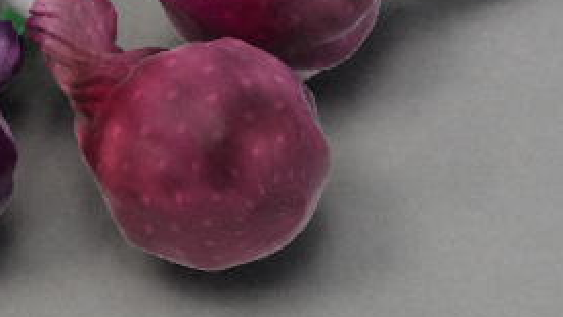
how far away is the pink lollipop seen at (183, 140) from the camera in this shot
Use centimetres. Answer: Around 40.9 centimetres.
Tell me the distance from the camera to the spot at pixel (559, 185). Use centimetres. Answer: Around 43.7 centimetres.
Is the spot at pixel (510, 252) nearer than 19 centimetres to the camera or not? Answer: No.
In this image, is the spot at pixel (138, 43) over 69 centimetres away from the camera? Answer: No.
